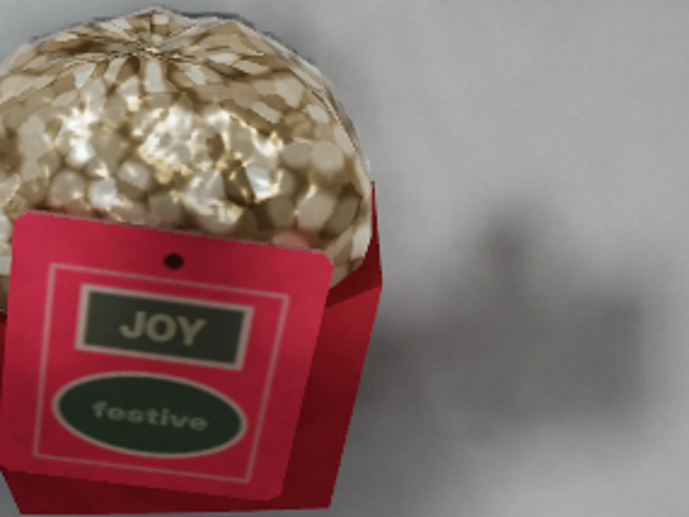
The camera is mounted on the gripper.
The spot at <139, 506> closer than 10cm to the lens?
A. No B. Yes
A. No

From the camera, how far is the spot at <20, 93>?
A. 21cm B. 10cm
A. 21cm

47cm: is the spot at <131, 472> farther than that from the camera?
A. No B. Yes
A. No

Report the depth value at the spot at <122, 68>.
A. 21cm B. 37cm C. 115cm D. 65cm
A. 21cm

